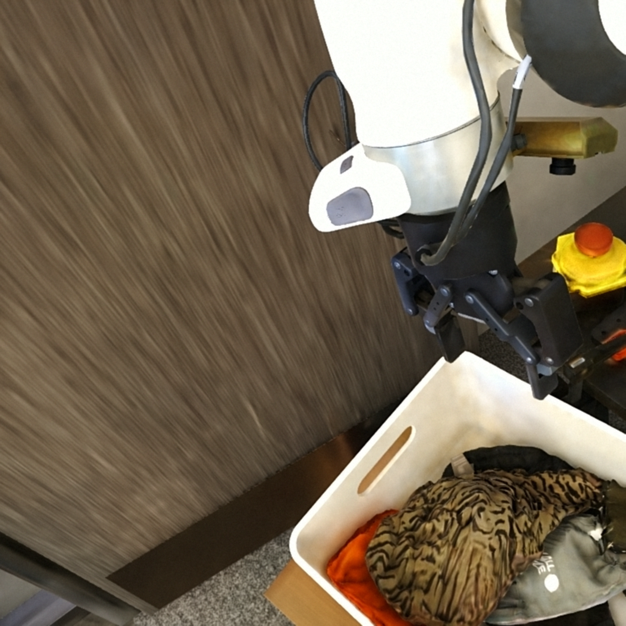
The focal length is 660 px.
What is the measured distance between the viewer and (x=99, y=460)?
3.554 ft

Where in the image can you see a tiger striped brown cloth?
(434, 540)

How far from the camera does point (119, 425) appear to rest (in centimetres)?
105.3

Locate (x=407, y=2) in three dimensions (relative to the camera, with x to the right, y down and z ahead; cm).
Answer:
(4.8, -15.8, 33.3)

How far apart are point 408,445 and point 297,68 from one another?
47.1 cm

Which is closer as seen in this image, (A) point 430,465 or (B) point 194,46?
(B) point 194,46

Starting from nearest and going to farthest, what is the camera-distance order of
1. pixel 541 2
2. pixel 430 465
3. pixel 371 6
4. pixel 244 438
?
pixel 541 2, pixel 371 6, pixel 430 465, pixel 244 438

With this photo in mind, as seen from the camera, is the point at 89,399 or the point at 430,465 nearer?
the point at 430,465

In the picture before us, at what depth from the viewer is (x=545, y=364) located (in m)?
0.449

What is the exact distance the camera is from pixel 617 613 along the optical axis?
2.210 feet

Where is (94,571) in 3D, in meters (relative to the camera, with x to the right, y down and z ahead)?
(-0.428, 0.506, 1.283)

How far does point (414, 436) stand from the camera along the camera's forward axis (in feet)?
2.486

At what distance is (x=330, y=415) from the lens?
1.326 meters

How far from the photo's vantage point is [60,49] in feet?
2.170

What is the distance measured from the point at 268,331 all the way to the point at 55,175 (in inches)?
17.36

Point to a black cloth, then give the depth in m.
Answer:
[509,461], 0.759 m

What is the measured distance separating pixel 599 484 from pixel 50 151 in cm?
69.8

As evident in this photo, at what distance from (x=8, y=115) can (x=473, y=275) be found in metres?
0.520

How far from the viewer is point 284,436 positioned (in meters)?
1.297
